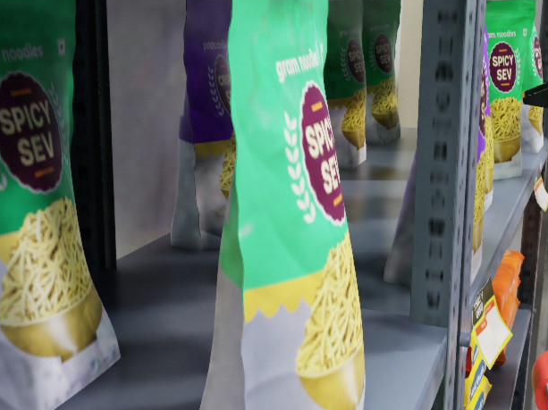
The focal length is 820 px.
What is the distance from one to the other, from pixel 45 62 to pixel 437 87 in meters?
0.30

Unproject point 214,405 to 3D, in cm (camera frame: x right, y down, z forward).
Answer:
(-3.3, 11.0, 45.0)

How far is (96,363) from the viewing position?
58.6 centimetres

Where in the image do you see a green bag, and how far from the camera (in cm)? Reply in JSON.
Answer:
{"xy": [265, 311], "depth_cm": 41.5}

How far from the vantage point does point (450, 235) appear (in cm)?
66.5

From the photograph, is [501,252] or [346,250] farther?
[501,252]

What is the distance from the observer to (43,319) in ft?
1.74

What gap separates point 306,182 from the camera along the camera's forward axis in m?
0.42

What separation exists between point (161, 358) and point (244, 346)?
0.724ft

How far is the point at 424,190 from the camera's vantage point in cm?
66.5

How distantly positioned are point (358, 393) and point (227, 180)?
1.534 feet

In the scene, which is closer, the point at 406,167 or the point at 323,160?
the point at 323,160

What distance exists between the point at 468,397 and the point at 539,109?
0.61 meters

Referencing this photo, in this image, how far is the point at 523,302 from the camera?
1.83 meters

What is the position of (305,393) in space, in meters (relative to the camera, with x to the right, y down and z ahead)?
(0.017, 0.101, 0.438)

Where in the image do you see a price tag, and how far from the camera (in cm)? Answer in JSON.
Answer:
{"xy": [541, 197], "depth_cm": 142.3}

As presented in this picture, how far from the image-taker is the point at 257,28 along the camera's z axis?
39.1cm

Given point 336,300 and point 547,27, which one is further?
point 547,27

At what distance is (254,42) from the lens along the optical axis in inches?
15.26
